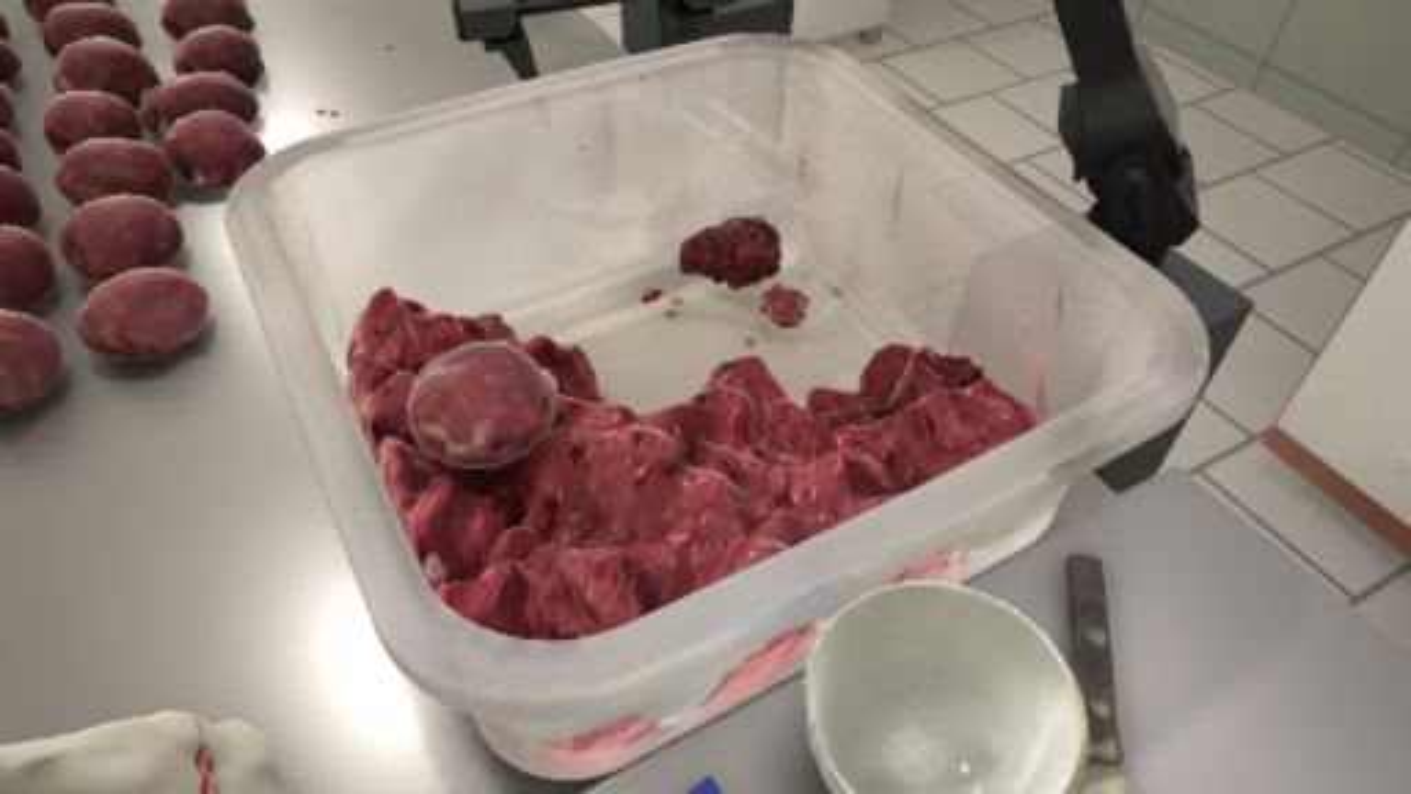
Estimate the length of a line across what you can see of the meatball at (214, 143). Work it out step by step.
True span ≈ 6.2 cm
Endpoints: (179, 176), (239, 121)
Apparent span = √((239 - 179)² + (176 - 121)²) = 81 px
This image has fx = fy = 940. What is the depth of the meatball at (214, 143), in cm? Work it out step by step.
Distance = focal length · true span / apparent span = 940 · 6.2 / 81 = 72.0 cm
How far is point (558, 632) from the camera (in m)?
0.404
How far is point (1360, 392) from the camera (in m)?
1.469
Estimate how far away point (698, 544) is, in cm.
42.4
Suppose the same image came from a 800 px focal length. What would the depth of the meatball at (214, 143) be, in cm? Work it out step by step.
Distance = focal length · true span / apparent span = 800 · 6.2 / 81 = 61.2 cm
